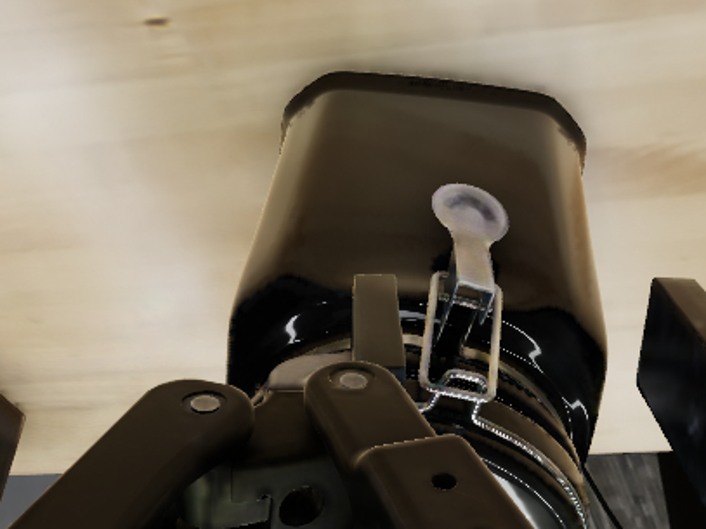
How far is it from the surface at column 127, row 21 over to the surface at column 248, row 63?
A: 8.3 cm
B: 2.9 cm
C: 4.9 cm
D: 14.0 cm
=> C
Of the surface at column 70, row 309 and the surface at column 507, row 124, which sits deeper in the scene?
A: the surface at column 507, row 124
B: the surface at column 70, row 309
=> B
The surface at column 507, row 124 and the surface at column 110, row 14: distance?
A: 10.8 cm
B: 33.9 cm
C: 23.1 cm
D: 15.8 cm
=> D
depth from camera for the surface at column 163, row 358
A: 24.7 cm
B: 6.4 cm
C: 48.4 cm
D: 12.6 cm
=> C
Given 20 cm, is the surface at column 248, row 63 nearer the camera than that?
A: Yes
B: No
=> B
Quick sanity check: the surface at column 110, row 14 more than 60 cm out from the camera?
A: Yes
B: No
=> B
